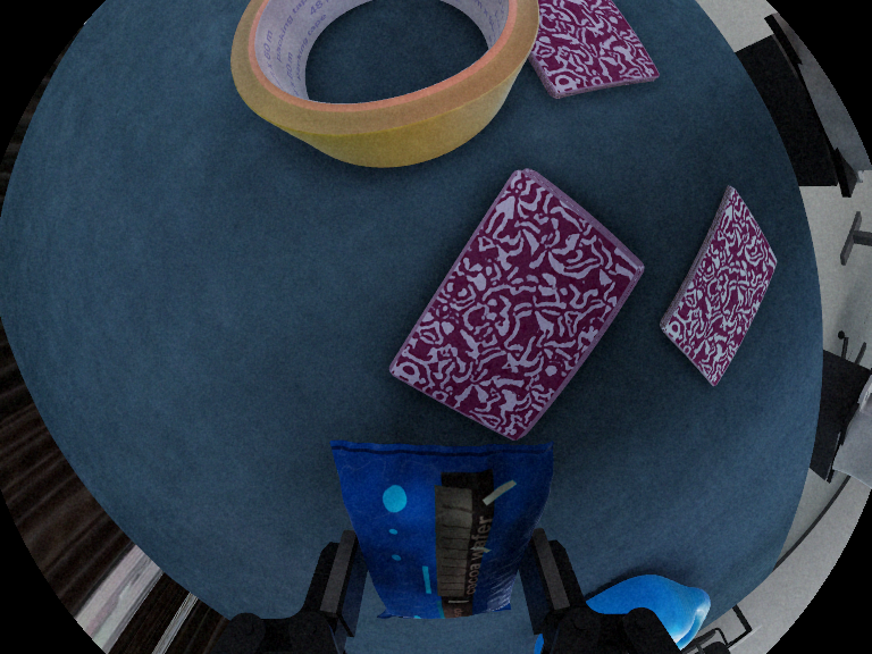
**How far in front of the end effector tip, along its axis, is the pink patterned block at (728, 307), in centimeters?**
4.1 cm

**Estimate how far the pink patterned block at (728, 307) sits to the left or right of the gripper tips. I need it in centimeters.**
right by 14.9 cm

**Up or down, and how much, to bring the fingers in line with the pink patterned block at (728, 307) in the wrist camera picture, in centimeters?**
up by 8.6 cm

